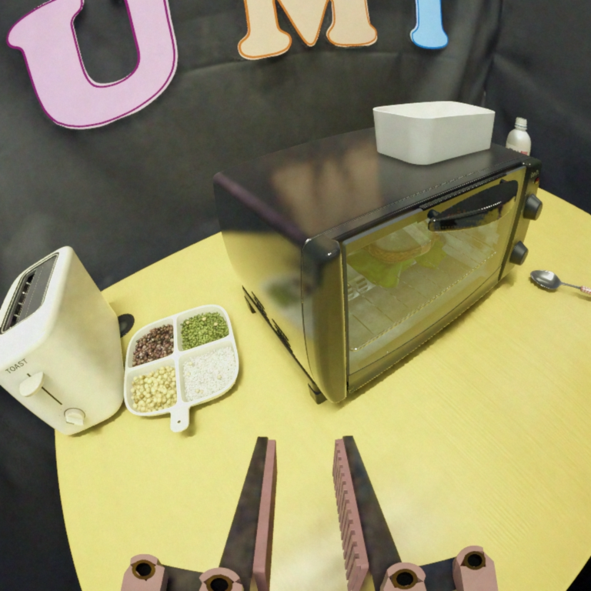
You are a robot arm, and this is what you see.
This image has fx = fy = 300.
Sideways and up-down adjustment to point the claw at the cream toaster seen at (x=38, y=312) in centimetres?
29.0 centimetres left, 1.3 centimetres up

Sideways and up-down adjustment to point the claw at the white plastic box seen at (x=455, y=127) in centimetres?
15.4 centimetres right, 19.6 centimetres up

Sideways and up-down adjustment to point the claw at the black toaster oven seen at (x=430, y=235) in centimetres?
10.2 centimetres right, 8.5 centimetres up

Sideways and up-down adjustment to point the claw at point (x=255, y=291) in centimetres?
4.7 centimetres left, 2.0 centimetres up

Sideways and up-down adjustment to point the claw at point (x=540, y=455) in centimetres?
25.5 centimetres right, 12.5 centimetres down

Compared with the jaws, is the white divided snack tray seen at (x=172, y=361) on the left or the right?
Left

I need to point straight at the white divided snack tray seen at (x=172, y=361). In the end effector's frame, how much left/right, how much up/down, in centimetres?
16.6 centimetres left, 8.0 centimetres down

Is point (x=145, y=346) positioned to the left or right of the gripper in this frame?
Left

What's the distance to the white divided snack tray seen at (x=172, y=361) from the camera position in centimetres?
~37.3 centimetres

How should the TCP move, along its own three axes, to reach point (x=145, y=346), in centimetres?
22.1 centimetres left, 7.3 centimetres down, 28.2 centimetres forward

